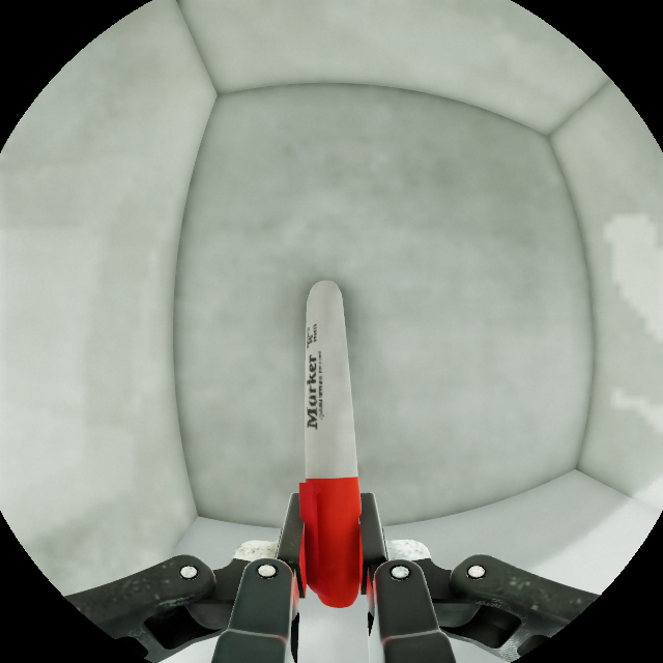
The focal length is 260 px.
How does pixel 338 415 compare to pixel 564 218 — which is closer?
pixel 338 415

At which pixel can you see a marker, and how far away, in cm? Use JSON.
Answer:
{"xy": [329, 393], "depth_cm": 8.9}

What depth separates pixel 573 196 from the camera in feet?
0.440

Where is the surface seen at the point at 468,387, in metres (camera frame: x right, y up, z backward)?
(0.078, -0.032, -0.131)

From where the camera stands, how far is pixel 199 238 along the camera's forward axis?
13.0 cm

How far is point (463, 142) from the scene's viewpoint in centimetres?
13.4

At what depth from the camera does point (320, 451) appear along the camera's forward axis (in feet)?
0.262

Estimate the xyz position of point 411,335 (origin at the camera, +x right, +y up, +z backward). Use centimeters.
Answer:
(4.2, -0.2, -13.1)

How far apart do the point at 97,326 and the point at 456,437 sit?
184 mm

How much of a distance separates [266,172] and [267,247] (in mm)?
50

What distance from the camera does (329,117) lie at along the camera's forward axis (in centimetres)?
13.3

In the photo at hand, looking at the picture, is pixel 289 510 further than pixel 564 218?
No

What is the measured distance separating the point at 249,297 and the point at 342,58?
0.182 metres

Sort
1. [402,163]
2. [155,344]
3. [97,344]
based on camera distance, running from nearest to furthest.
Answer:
1. [97,344]
2. [155,344]
3. [402,163]

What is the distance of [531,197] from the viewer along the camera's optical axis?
135mm

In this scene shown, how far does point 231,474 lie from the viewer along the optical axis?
12.8cm

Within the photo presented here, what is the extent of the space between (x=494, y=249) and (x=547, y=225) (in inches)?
2.62

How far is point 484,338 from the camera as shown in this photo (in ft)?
0.433
